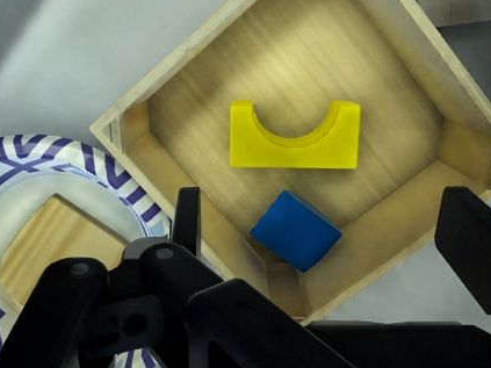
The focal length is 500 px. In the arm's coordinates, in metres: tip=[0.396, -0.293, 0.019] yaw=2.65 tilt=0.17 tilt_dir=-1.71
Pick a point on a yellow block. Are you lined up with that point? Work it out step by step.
Yellow block: at (245, 128)
Going straight down, the gripper lands at: (293, 156)
Gap right in the image ≈ -0.023 m
Gap up in the image ≈ 0.013 m
Image right, in the arm's axes = (cos(yaw), sin(yaw)) = (cos(2.65), sin(2.65)) = (-0.882, 0.472)
Image up, in the arm's axes = (-sin(yaw), cos(yaw)) = (-0.472, -0.882)
Move = gap right * image right + gap up * image up = -0.023 * (-0.882, 0.472) + 0.013 * (-0.472, -0.882) = (0.014, -0.022) m
Goal = tip + move = (0.396, -0.293) + (0.014, -0.022) = (0.410, -0.315) m
Length of the move = sqrt(0.014^2 + (-0.022)^2) = 0.026 m
Lined up (within 0.02 m)? 0.026 >= 0.02, so no
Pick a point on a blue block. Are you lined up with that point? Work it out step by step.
Blue block: at (283, 226)
Going straight down, the gripper lands at: (293, 156)
Gap right in the image ≈ -0.002 m
Gap up in the image ≈ -0.041 m
Image right, in the arm's axes = (cos(yaw), sin(yaw)) = (cos(2.65), sin(2.65)) = (-0.882, 0.472)
Image up, in the arm's axes = (-sin(yaw), cos(yaw)) = (-0.472, -0.882)
Move = gap right * image right + gap up * image up = -0.002 * (-0.882, 0.472) + (-0.041) * (-0.472, -0.882) = (0.021, 0.035) m
Goal = tip + move = (0.396, -0.293) + (0.021, 0.035) = (0.417, -0.258) m
Length of the move = sqrt(0.021^2 + 0.035^2) = 0.041 m
Lined up (within 0.02 m)? 0.041 >= 0.02, so no
